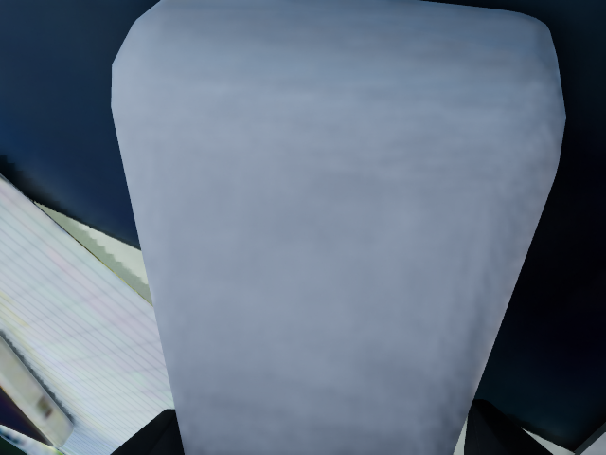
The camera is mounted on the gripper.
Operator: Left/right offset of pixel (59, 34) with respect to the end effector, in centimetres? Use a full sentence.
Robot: For the fingers to line up with pixel (59, 34), the hand should shift 4.2 cm left.
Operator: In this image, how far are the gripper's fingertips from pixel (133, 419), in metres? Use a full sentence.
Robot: Pixel (133, 419) is located 0.120 m from the end effector's fingertips.
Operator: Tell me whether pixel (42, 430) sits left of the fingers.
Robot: Yes
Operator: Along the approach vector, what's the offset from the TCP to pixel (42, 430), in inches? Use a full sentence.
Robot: Along the tool axis, pixel (42, 430) sits beyond the tool tip by 3.3 in.
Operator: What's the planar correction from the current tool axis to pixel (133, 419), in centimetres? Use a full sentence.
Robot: The in-plane displacement from the gripper axis to pixel (133, 419) amounts to 6.7 cm left and 6.8 cm down.
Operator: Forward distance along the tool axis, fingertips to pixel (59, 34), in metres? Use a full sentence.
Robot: Looking down the gripper's axis, the fingertips are behind pixel (59, 34) by 0.008 m.
